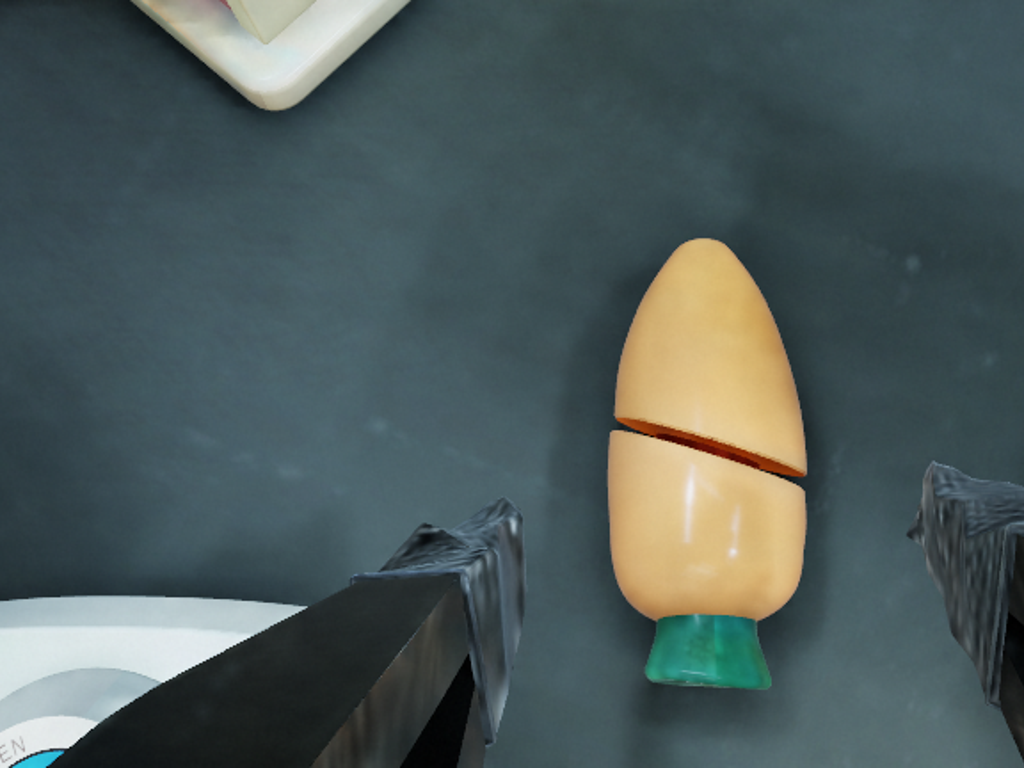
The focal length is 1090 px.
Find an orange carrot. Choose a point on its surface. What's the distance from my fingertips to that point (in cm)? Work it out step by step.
Where the fingertips would meet: at (714, 504), depth ≈ 14.6 cm
Orange carrot: at (703, 509), depth ≈ 17.8 cm
Ahead = object depth - fingertip depth = 17.8 - 14.6 = 3.2 cm
Right of the fingertips ≈ 0.1 cm
Down from the fingertips ≈ 0.4 cm
Straight-line distance = √(ahead² + right² + down²) = √(3.2² + 0.1² + 0.4²) = 3.2 cm
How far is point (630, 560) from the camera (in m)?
0.183
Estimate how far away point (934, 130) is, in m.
0.238
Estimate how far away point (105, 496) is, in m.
0.212
